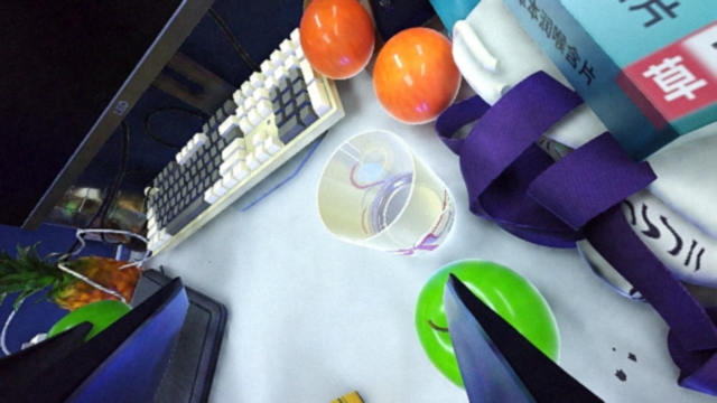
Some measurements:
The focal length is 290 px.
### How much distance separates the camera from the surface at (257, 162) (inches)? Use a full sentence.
The z-distance from the camera to the surface at (257, 162) is 14.1 inches.

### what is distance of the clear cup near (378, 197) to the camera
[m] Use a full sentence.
The estimated depth of the clear cup near (378, 197) from the camera is 0.273 meters.

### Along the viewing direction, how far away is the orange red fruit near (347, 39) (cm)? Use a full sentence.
The orange red fruit near (347, 39) lies at roughly 26.4 centimeters from the camera.

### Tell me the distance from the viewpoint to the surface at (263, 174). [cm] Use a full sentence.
From the viewpoint of this photo, the surface at (263, 174) is 37.0 centimeters away.

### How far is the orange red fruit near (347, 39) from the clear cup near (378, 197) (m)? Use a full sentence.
As the crow flies, the orange red fruit near (347, 39) to the clear cup near (378, 197) is 0.148 meters.

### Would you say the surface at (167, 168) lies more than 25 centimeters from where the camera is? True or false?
True.

